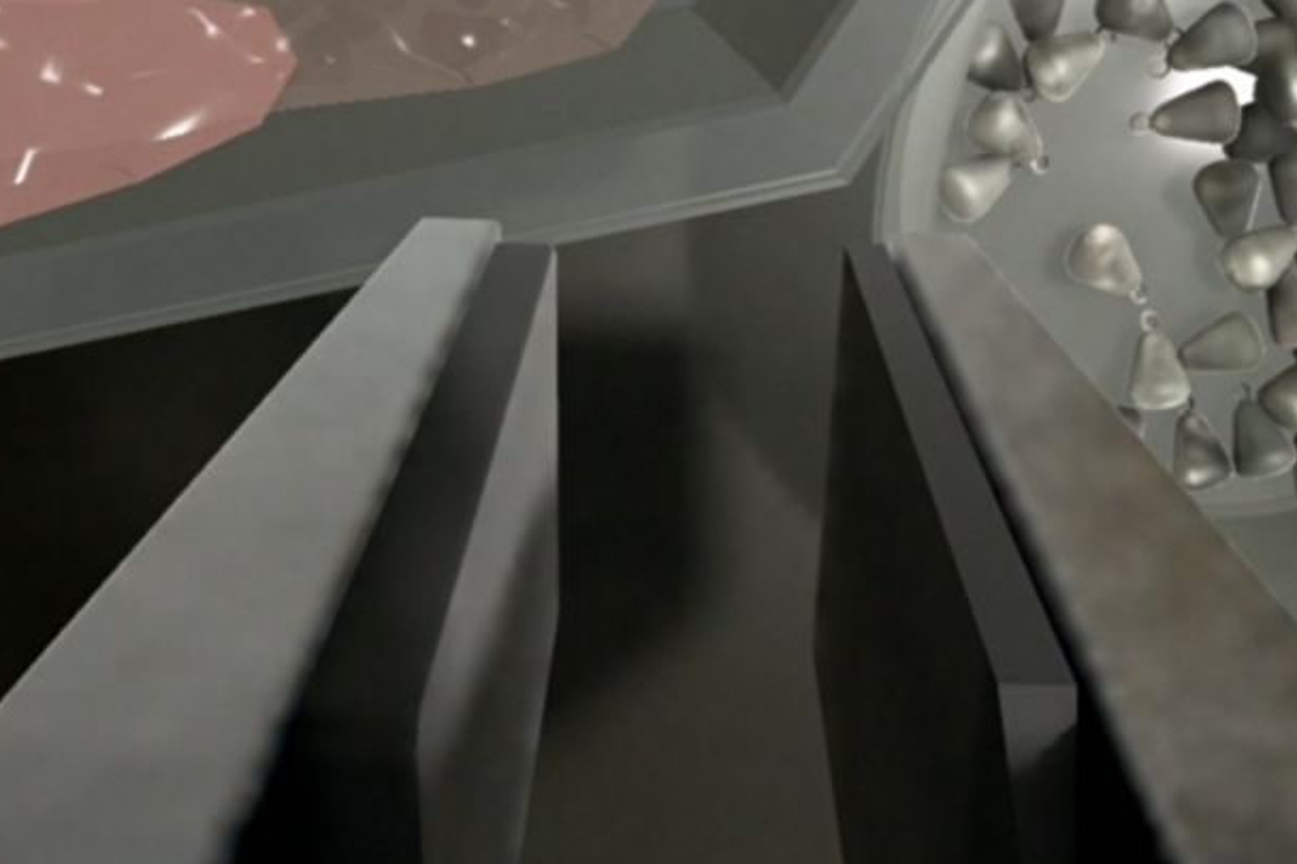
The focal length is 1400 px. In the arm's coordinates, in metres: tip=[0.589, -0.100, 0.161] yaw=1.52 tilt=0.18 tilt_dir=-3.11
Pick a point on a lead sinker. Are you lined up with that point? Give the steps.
Lead sinker: at (1076, 54)
Spot straight below the gripper: (697, 210)
Error right in the picture ≈ 0.051 m
Error up in the picture ≈ 0.024 m
Picture right, in the arm's axes = (cos(yaw), sin(yaw)) = (cos(1.52), sin(1.52)) = (0.051, 0.999)
Picture up, in the arm's axes = (-sin(yaw), cos(yaw)) = (-0.999, 0.051)
Move = error right × picture right + error up × picture up = 0.051 × (0.051, 0.999) + 0.024 × (-0.999, 0.051) = (-0.021, 0.052) m
Target = tip + move = (0.589, -0.100) + (-0.021, 0.052) = (0.568, -0.048) m
Distance to move = √((-0.021)² + 0.052²) = 0.056 m
Lined up (within 0.02 m)? 0.056 ≥ 0.02, so no
